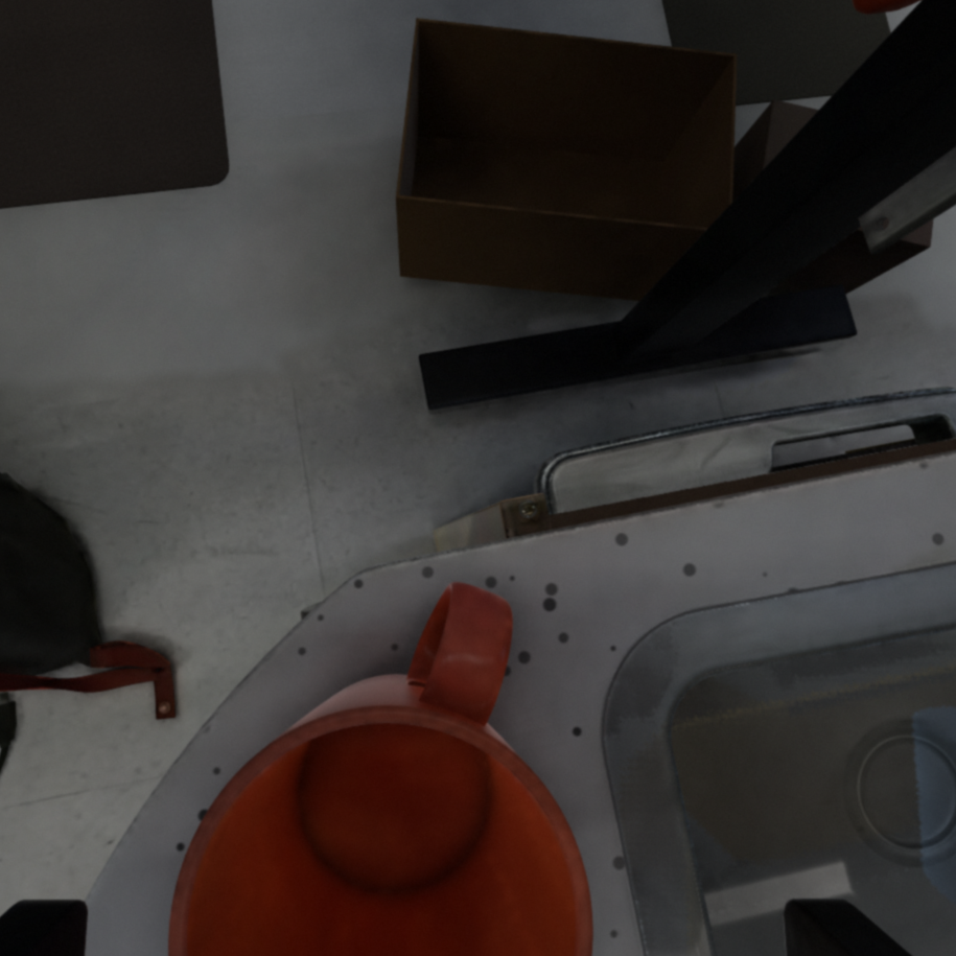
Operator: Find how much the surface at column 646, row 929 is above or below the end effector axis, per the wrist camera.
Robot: 3.5 centimeters down
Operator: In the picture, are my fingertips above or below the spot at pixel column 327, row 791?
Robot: Below
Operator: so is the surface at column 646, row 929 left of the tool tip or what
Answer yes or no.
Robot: No
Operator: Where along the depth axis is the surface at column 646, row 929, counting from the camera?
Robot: 10.5 centimeters
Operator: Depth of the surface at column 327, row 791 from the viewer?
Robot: 10.3 centimeters
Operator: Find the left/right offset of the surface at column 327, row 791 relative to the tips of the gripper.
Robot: 2.3 centimeters left
